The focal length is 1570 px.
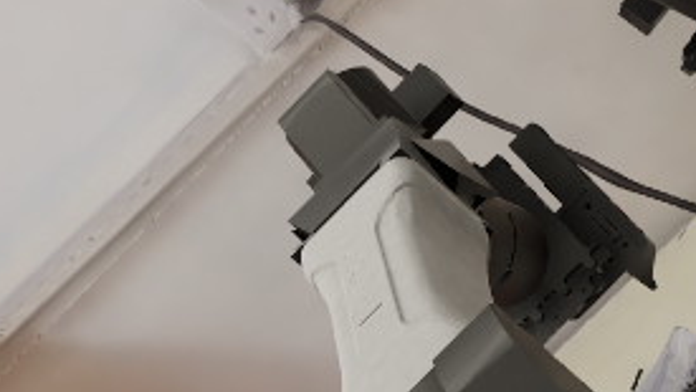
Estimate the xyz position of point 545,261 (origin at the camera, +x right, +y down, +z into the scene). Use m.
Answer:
(0.104, 0.035, 0.823)

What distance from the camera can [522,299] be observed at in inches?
32.55

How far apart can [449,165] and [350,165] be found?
0.046 metres

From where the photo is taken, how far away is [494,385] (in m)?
0.463

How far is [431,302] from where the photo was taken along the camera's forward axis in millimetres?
533

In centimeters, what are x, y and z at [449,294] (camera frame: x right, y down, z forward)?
(3.6, 3.5, 55.2)

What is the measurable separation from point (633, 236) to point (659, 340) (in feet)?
1.409

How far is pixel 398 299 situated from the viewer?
1.806 ft

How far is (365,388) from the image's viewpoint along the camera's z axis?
1.700 ft

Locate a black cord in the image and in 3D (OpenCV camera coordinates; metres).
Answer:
[608,173], at (0.174, -0.015, 1.039)

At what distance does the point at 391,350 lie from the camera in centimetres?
52.3

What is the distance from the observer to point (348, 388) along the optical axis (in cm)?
53.5

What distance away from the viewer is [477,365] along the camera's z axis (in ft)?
1.530
